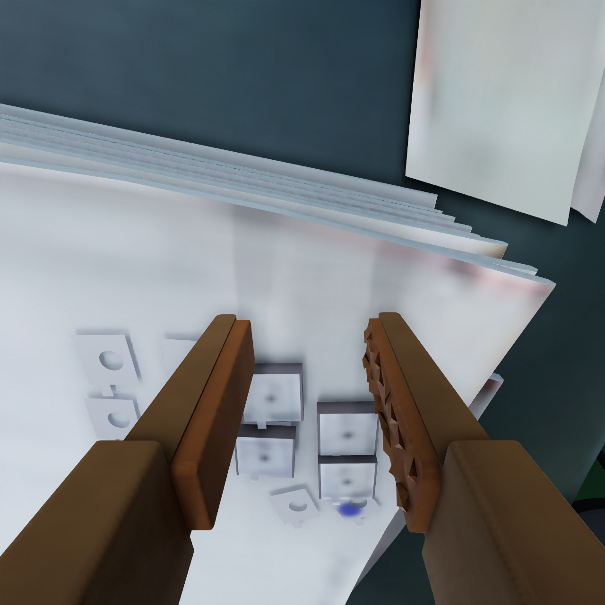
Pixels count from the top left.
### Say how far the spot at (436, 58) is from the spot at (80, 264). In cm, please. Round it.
Around 12 cm.

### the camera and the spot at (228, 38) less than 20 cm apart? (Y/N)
Y.

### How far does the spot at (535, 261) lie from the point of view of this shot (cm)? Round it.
Looks like 13 cm.

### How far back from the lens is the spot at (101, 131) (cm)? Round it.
Looks like 11 cm.

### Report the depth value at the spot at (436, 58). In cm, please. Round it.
I'd estimate 10 cm.

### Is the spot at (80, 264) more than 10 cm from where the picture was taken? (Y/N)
N.

